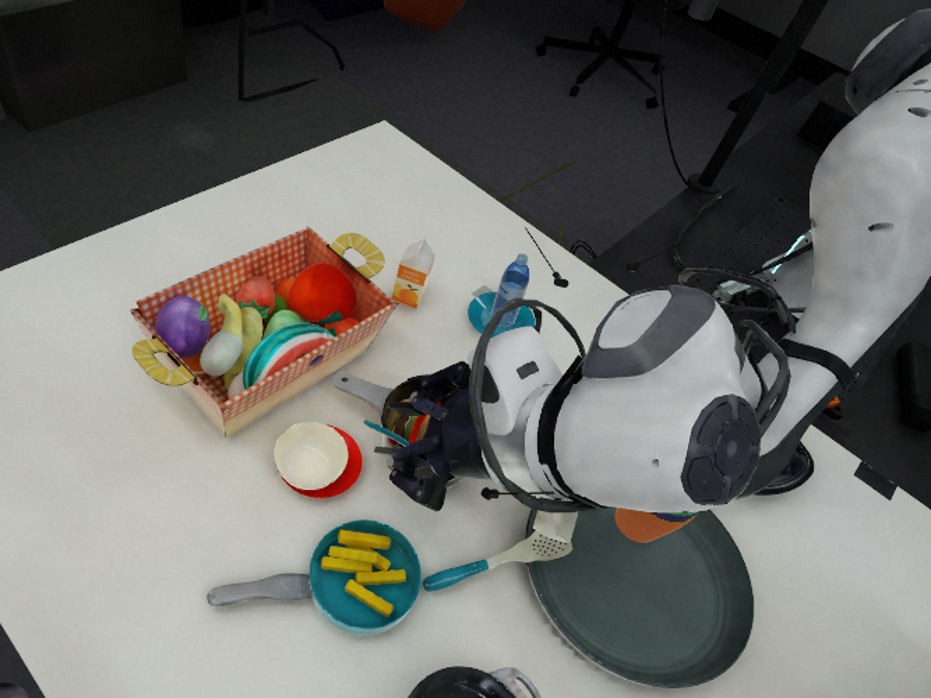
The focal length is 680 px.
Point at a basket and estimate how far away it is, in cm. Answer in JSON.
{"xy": [296, 260], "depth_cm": 91.8}
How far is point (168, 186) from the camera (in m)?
2.27
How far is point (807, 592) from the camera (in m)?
0.78
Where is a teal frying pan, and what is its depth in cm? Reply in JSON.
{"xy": [358, 621], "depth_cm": 68.1}
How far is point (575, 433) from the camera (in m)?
0.46
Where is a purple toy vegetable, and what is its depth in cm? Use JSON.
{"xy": [189, 327], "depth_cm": 75.7}
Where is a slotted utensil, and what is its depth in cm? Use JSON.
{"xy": [447, 580], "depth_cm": 71.1}
